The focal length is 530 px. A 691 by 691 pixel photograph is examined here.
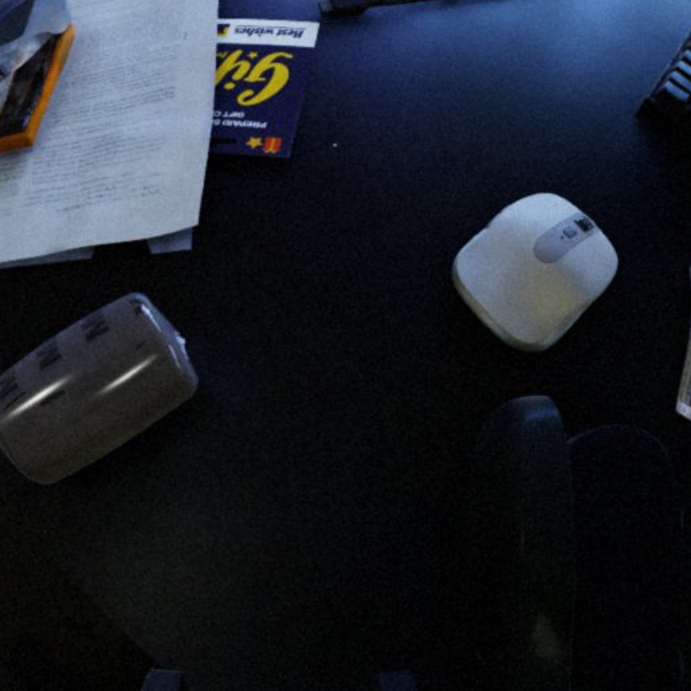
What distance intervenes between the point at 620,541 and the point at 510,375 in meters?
0.094

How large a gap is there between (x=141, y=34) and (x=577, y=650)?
0.425 m

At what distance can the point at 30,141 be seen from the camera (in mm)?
261

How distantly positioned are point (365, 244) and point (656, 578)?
196 mm

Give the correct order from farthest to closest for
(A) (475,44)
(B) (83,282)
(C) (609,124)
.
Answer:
(A) (475,44), (C) (609,124), (B) (83,282)

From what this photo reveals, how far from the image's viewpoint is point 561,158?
28.8cm

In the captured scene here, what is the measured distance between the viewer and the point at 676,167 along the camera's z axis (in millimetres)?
297

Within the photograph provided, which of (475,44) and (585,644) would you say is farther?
(475,44)

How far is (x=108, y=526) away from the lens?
0.653 feet

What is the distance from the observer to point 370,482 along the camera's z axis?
0.703ft

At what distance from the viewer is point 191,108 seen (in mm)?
278

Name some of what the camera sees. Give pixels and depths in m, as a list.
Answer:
- grey patterned cylinder (145,377): 0.181 m
- eyeglass case (611,584): 0.157 m

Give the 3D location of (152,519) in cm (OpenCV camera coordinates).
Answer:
(-7.9, 7.3, 20.2)

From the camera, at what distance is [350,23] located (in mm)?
326

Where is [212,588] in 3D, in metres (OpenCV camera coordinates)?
(-0.052, 0.098, 0.194)

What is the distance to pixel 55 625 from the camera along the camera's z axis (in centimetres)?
77.8

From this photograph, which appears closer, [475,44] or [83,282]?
[83,282]

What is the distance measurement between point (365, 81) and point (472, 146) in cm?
8.0
